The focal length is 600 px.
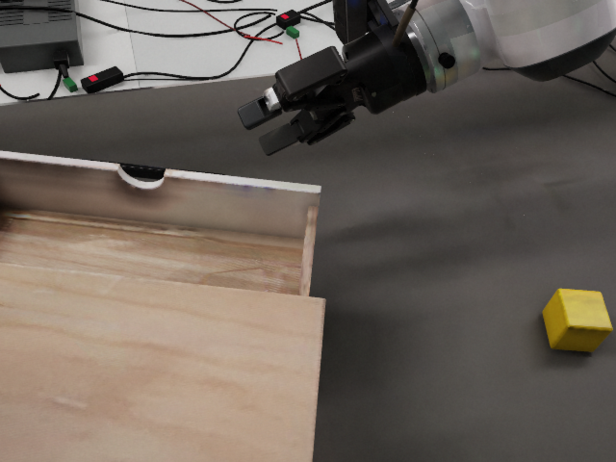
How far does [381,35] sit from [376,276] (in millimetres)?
287

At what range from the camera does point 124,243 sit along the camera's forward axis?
566mm

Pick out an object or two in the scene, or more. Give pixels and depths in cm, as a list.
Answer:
- yellow block (565, 318): 63.4 cm

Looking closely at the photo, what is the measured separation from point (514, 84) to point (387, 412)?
62.3cm

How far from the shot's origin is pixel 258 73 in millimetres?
961

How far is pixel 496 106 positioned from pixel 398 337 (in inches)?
18.21

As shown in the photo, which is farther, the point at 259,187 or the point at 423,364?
the point at 423,364

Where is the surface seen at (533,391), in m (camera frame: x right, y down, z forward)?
(0.240, 0.170, 0.632)

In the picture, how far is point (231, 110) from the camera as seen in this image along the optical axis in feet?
2.92

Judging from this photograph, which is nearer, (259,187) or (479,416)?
(259,187)

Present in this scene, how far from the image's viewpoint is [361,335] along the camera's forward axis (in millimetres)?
661

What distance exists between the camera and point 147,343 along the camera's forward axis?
0.41 m

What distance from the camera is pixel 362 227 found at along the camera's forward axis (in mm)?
761

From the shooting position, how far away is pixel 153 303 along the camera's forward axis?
1.425ft

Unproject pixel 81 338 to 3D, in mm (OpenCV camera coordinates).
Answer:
(-157, 74, 413)

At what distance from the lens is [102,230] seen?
57.5 cm

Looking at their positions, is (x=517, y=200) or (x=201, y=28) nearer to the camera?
(x=517, y=200)

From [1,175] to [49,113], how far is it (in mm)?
343
